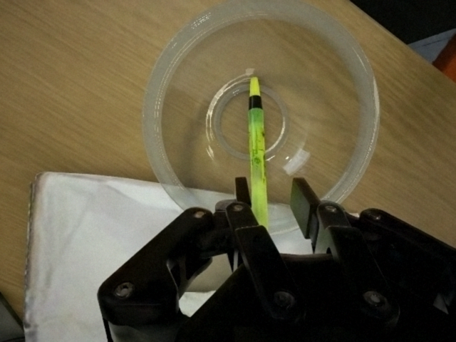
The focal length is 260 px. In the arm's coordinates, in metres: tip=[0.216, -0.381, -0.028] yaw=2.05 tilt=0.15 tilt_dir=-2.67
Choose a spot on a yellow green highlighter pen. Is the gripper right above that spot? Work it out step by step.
Yellow green highlighter pen: pixel (260, 182)
Where the gripper would land: (259, 173)
Gap right in the picture ≈ 0.000 m
Gap up in the picture ≈ -0.006 m
Picture right, in the arm's axes = (cos(yaw), sin(yaw)) = (cos(2.05), sin(2.05)) = (-0.461, 0.887)
Picture up, in the arm's axes = (-sin(yaw), cos(yaw)) = (-0.887, -0.461)
Move = gap right · picture right + gap up · picture up = 0.000 · (-0.461, 0.887) + (-0.006) · (-0.887, -0.461) = (0.005, 0.003) m
Goal = tip + move = (0.216, -0.381) + (0.005, 0.003) = (0.221, -0.378) m
Length of the move = √(0.005² + 0.003²) = 0.006 m
Lined up (within 0.02 m)? 0.006 < 0.02, so yes
